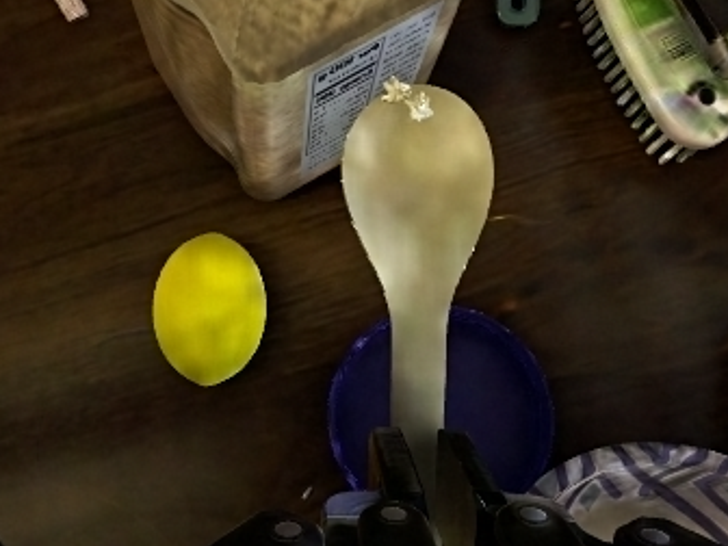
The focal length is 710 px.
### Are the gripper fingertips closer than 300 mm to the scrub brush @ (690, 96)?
Yep

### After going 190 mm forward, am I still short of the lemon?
Nope

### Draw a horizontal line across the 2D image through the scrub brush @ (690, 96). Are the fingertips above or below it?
Below

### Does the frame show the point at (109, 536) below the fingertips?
Yep

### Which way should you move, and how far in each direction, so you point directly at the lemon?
Left by 66 mm, then up by 13 mm

